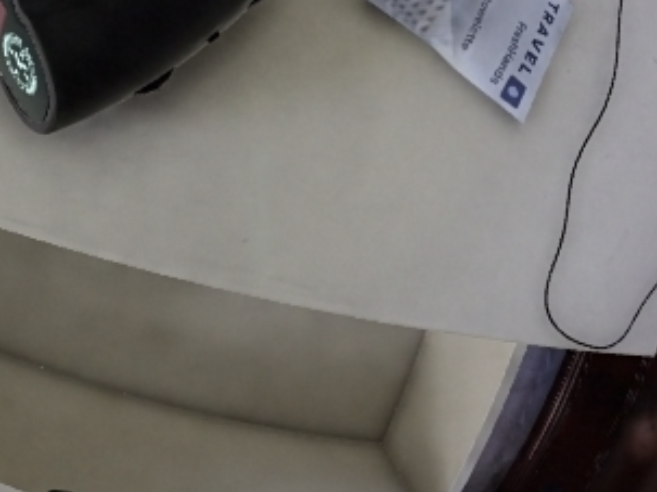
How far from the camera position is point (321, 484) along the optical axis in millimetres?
316

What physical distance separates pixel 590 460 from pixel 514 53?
93.2 cm

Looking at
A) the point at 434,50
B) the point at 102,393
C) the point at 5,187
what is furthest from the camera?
the point at 102,393

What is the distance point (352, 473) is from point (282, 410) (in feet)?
0.247

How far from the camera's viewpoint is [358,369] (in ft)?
1.241

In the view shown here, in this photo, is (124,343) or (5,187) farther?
(124,343)

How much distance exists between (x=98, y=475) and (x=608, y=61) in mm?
334

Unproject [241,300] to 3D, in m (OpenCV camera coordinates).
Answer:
(-0.062, 0.040, 0.348)

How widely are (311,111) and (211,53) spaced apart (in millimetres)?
38

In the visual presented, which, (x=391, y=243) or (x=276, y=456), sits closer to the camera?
(x=391, y=243)

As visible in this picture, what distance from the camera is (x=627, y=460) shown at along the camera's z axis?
28.48 inches

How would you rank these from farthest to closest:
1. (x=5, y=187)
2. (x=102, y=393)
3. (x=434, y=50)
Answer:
(x=102, y=393) > (x=434, y=50) > (x=5, y=187)

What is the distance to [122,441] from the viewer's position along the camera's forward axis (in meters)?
0.286

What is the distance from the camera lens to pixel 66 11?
0.091 metres

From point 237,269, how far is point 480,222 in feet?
0.293

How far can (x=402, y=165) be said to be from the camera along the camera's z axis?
0.165m

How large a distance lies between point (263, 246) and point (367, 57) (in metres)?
0.072

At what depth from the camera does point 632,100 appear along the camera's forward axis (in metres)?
0.185

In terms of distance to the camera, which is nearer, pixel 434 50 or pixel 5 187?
pixel 5 187

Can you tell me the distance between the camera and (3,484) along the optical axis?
19.8 cm

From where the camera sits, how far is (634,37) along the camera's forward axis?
181mm

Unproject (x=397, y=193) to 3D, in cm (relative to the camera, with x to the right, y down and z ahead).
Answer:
(2.4, -1.7, 16.7)

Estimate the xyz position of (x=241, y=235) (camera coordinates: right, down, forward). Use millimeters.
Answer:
(-28, -3, 157)
